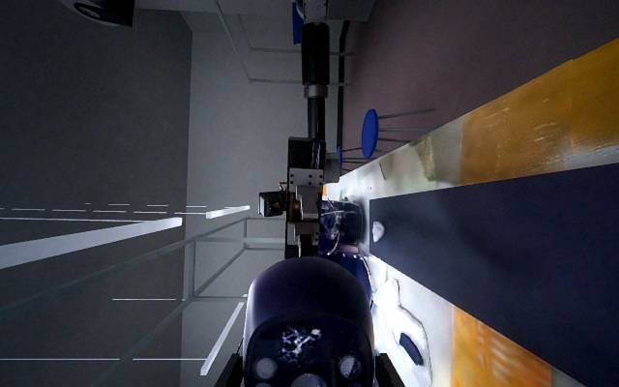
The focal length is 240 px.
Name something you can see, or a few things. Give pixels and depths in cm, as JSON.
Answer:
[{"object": "white sheet", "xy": [393, 308], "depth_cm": 32.0}]

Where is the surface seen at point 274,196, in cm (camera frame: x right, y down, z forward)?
(-4.2, 0.4, 28.0)

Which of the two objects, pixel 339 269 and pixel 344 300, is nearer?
pixel 344 300

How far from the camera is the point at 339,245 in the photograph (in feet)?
1.609

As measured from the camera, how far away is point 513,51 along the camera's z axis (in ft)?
3.231

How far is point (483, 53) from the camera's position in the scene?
1.150 metres

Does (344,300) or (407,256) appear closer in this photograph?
(344,300)

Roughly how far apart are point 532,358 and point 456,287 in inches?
2.49

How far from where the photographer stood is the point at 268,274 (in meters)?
0.155

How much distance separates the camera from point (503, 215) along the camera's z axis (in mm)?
151

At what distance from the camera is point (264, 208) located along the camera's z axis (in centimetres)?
26.9

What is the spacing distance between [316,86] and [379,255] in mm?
317

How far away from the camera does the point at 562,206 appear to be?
0.117m

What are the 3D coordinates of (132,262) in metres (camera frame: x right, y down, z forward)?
(-0.979, 0.384, 1.305)

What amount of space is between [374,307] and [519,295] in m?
0.301

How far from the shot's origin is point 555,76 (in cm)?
12.5

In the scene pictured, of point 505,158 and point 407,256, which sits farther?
point 407,256

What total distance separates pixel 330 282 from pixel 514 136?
14.7 centimetres
